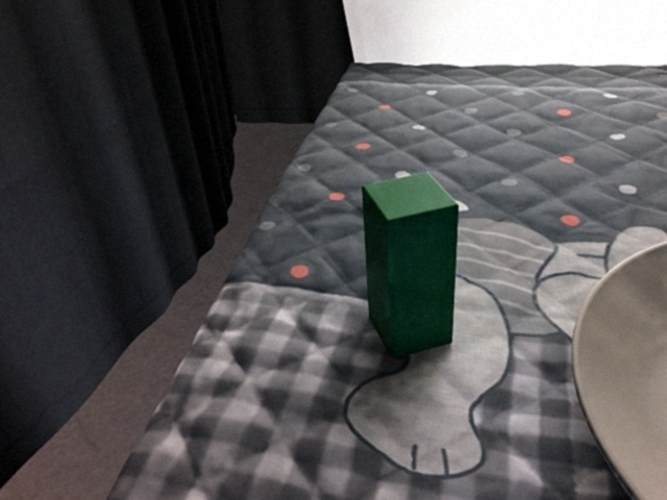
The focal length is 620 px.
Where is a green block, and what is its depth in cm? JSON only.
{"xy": [422, 322], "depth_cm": 24.8}
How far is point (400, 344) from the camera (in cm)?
25.1
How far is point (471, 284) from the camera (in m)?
0.291
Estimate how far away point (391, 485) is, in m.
0.205
